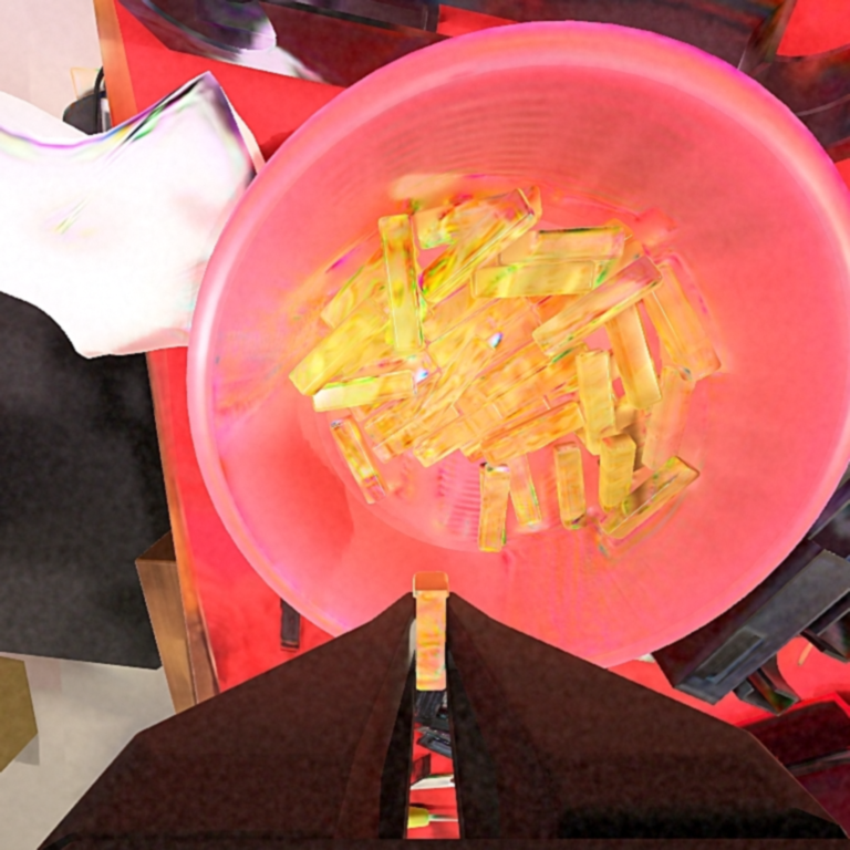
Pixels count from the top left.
How far is the translucent yellow block at pixel x=462, y=263 displaced sideways from the gripper fingers?
Answer:
9 mm to the right
In the wrist image, what vertical offset does the translucent yellow block at pixel x=462, y=263 have from the end effector's pointing axis?
1. 99 mm up
2. 99 mm down
Answer:
1
In gripper-forward terms, how far away is the translucent yellow block at pixel x=462, y=263 from the tips?
Answer:
10 mm
